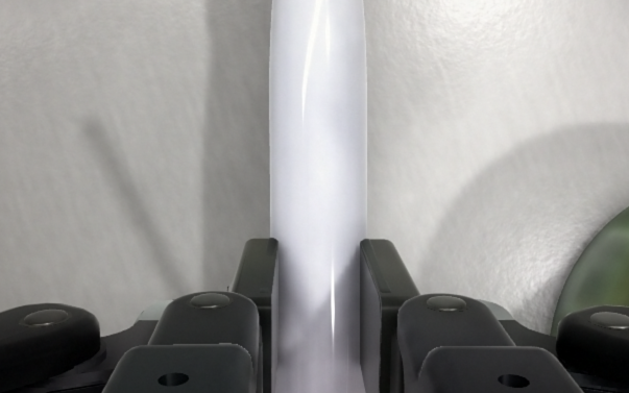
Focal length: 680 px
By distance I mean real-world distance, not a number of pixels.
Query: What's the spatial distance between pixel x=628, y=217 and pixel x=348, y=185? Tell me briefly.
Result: distance from pixel x=628, y=217 to pixel x=348, y=185 is roughly 3.6 in
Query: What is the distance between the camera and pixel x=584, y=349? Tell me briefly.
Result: Pixel x=584, y=349 has a depth from the camera of 3.0 in.
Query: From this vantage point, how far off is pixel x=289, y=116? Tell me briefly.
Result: Looking through the camera, pixel x=289, y=116 is about 4.8 in away.
